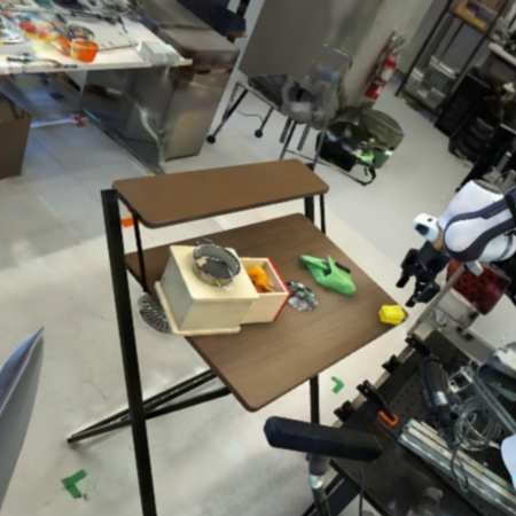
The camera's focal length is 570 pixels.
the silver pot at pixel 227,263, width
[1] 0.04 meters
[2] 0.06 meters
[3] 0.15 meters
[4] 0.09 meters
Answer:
[4] 0.09 meters
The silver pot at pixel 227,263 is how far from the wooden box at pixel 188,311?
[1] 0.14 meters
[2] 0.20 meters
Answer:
[1] 0.14 meters
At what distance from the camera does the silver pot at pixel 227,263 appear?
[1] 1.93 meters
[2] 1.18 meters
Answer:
[2] 1.18 meters
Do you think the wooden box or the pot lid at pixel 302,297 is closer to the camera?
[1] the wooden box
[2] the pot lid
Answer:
[1] the wooden box
